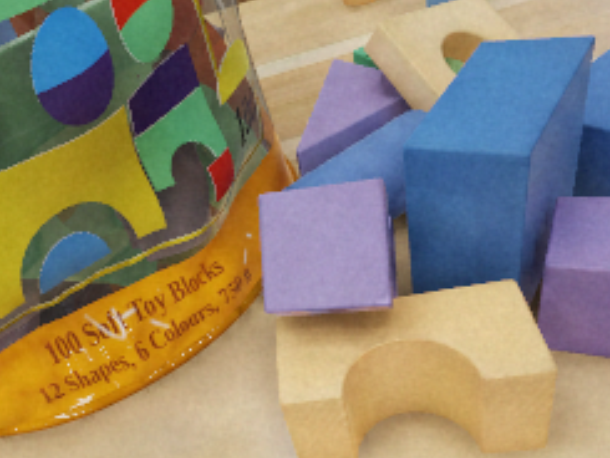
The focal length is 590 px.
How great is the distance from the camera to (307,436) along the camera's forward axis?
0.182 meters

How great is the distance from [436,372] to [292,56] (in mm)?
353

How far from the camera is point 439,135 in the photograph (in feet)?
0.655

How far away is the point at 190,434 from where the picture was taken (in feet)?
0.694

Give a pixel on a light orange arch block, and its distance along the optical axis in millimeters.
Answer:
[394, 364], 192 millimeters

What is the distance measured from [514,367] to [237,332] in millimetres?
118

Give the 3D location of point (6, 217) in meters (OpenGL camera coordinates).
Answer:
(-0.098, 0.004, -0.183)

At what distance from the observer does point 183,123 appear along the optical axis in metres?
0.219

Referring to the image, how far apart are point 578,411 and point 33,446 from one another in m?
0.198

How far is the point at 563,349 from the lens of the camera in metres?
0.219

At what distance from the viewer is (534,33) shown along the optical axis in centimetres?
42.8

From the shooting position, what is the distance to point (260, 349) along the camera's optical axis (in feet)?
0.794

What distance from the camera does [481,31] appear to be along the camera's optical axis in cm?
33.3

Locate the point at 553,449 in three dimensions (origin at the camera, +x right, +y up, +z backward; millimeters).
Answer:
(74, -69, -190)
